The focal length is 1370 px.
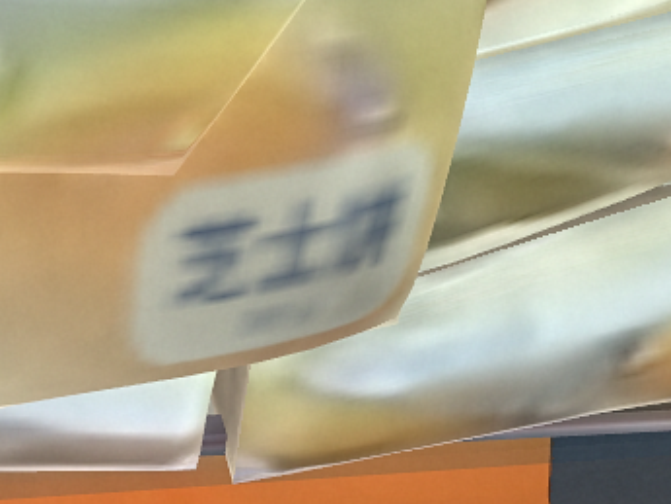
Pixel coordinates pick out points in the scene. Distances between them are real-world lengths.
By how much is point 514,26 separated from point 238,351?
67mm

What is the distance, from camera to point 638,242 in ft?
0.767

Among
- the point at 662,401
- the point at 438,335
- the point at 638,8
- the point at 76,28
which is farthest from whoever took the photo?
the point at 662,401

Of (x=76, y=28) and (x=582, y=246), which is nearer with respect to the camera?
(x=76, y=28)

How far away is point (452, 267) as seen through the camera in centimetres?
23.4

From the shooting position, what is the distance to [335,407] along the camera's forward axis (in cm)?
24.1

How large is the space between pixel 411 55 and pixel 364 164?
1.5cm

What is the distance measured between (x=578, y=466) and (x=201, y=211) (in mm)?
796

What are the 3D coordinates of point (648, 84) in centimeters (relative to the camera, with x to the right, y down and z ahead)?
(5.0, -2.7, 21.8)

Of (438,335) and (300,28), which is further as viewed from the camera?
(438,335)

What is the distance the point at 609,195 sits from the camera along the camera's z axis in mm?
230

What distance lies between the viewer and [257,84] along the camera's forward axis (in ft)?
0.508

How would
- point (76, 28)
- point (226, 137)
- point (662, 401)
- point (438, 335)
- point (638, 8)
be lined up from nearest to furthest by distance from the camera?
point (76, 28) < point (226, 137) < point (638, 8) < point (438, 335) < point (662, 401)

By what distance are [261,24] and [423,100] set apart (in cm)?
3.2

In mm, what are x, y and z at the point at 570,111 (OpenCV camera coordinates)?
(37, -22, 218)

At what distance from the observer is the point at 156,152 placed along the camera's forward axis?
5.87 inches

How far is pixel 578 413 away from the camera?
0.832ft

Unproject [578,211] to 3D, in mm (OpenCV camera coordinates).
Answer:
(41, -7, 231)

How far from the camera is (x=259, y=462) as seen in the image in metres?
0.249

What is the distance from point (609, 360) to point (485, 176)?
1.85 inches

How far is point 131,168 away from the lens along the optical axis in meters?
0.152

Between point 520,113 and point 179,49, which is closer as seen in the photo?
point 179,49
